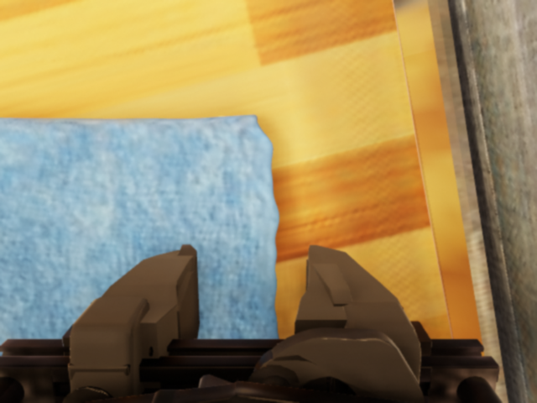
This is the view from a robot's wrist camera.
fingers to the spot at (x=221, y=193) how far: The fingertips are 2.9 centimeters from the spot at (x=221, y=193).
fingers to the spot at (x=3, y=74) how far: The fingertips are 9.5 centimeters from the spot at (x=3, y=74).
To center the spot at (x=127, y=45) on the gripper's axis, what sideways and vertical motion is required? To line the gripper up with the spot at (x=127, y=45) in its own frame, it should move 3.6 centimeters to the left and 6.8 centimeters up.
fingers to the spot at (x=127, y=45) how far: The fingertips are 7.8 centimeters from the spot at (x=127, y=45).
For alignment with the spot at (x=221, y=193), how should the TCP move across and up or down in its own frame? The in-plane displacement from the gripper axis to the spot at (x=221, y=193) amounts to 0.9 centimeters to the left and 2.6 centimeters up.
